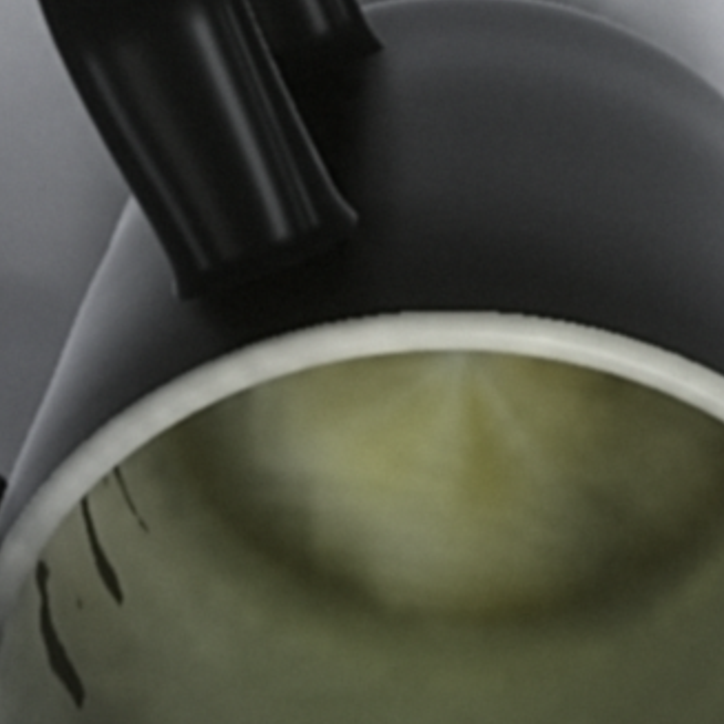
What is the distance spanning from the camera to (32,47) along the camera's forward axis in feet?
0.695

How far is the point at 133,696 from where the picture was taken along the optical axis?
0.560ft

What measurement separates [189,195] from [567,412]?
0.094m

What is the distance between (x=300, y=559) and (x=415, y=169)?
9.5 centimetres

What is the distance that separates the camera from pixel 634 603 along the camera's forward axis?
0.685ft

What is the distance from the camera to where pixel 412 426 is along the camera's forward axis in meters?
0.203

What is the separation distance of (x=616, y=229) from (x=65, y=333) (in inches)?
4.92

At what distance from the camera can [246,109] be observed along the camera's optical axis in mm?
116

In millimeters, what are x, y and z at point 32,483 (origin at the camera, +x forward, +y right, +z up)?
(121, -26, -9)

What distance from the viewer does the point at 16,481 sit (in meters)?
0.127

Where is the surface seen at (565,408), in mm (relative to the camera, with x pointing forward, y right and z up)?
(201, 27, -6)

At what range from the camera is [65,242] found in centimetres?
22.4

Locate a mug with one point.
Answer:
(441,587)

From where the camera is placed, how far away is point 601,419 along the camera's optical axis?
0.202m

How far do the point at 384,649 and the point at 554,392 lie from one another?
4.4cm
